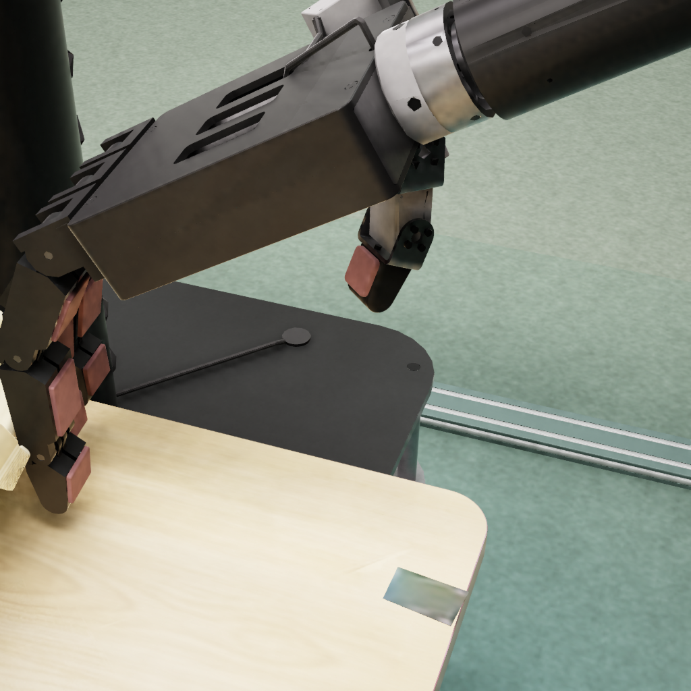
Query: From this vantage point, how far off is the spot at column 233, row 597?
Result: 53 cm
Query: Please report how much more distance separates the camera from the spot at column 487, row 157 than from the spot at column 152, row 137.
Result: 179 cm
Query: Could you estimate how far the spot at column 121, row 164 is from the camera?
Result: 47 cm
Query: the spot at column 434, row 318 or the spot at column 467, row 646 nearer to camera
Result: The spot at column 467, row 646
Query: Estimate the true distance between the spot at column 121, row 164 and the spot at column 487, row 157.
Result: 187 cm
